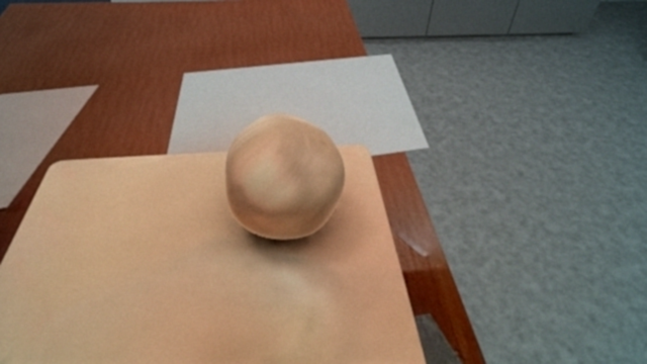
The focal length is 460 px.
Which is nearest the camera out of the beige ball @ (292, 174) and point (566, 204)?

The beige ball @ (292, 174)

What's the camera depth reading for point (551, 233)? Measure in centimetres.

About 136.6 centimeters

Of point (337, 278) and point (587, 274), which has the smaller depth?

Point (337, 278)

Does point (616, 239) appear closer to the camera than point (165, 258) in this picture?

No

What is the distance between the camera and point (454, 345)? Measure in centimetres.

About 27.1 centimeters

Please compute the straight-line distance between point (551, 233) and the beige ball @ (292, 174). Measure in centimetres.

About 139.1 centimeters

